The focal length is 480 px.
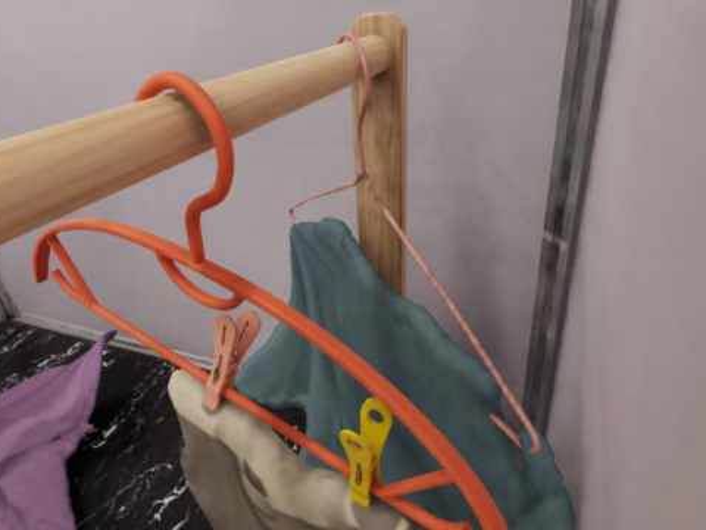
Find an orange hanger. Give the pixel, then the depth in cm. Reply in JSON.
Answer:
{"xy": [440, 446], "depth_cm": 20.9}

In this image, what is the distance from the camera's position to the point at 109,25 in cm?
73.4

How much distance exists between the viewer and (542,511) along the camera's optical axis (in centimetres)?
27.9

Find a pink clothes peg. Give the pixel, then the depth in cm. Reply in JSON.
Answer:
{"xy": [227, 340], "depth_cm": 28.3}

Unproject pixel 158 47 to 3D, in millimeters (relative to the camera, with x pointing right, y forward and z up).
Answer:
(-297, 727, 330)

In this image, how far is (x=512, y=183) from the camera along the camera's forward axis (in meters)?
0.614

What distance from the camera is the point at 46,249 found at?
1.163ft

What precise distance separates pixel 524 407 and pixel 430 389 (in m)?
0.405

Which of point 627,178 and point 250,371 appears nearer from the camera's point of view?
point 627,178

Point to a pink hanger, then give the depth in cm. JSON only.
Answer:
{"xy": [474, 339], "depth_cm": 29.8}

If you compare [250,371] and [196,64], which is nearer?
[250,371]

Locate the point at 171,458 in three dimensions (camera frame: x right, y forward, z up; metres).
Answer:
(-0.282, 0.742, -0.300)

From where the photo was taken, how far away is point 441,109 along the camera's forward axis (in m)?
0.624

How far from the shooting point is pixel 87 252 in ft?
3.231

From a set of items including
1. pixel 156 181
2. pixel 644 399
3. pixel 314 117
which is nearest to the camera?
pixel 644 399

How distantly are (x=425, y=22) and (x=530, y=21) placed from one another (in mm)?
123

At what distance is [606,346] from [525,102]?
1.301 ft

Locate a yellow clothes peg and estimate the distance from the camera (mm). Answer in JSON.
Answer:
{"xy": [356, 457], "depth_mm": 236}

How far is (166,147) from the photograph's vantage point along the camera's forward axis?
19.0 cm

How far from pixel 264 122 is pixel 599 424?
226 millimetres

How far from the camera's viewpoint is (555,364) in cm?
69.9
